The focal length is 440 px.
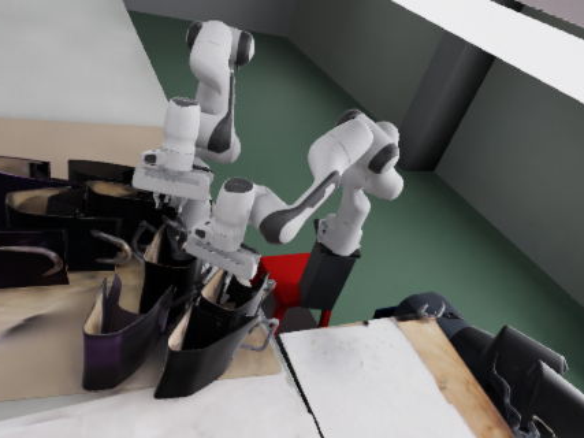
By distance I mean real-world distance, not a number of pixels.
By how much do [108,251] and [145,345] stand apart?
36.0cm

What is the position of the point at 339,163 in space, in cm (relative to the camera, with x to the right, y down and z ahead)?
(12.5, -14.5, 115.0)

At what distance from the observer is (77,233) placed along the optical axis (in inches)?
49.18

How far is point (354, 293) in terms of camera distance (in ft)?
9.062

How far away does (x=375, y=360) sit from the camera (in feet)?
4.639

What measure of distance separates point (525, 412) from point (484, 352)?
253 millimetres

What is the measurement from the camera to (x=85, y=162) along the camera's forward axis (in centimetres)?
143.1

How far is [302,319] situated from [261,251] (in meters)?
0.576

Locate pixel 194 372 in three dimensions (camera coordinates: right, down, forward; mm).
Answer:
(-233, 369, 1053)

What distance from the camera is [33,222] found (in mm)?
1191

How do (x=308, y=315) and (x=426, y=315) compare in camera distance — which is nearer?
(x=426, y=315)

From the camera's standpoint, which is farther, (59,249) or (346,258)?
(346,258)

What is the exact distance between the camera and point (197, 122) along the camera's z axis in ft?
3.670

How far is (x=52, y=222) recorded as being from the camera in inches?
47.44

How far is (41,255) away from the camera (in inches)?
47.00

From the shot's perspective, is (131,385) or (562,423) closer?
(131,385)

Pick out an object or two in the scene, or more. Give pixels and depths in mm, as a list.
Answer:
- black tote bag [25,260]: 1185 mm

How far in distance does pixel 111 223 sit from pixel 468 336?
132.9 cm
